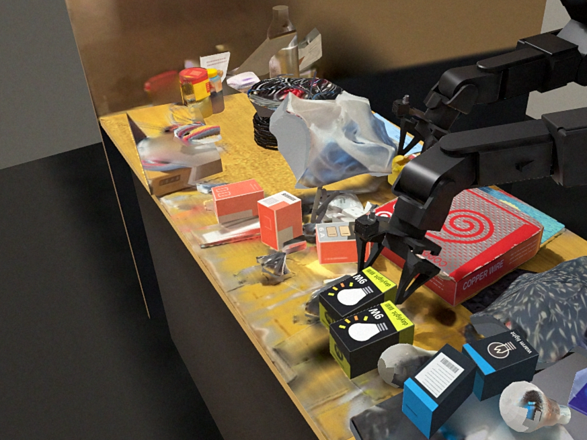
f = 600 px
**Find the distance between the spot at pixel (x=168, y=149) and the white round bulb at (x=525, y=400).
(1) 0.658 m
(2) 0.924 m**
2

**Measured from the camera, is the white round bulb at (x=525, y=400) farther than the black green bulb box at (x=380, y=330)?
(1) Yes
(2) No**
2

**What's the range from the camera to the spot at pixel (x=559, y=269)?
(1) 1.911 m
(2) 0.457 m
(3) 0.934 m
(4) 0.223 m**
3

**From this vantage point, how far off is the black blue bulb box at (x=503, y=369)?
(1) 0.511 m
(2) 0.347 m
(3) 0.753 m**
3

